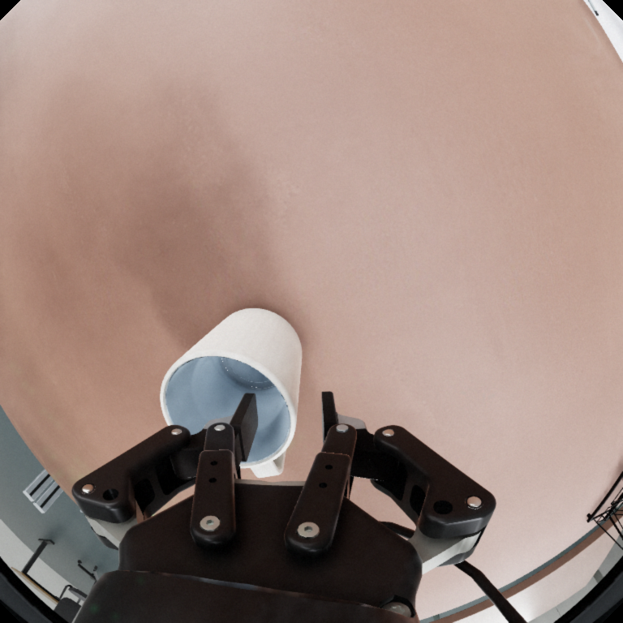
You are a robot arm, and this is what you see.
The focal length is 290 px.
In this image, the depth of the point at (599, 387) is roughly 262 millimeters.
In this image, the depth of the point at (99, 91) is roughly 189 millimeters.
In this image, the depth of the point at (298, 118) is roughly 204 millimeters.
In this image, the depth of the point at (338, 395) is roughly 262 millimeters.
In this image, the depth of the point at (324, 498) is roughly 70 millimeters.
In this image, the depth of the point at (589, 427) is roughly 279 millimeters.
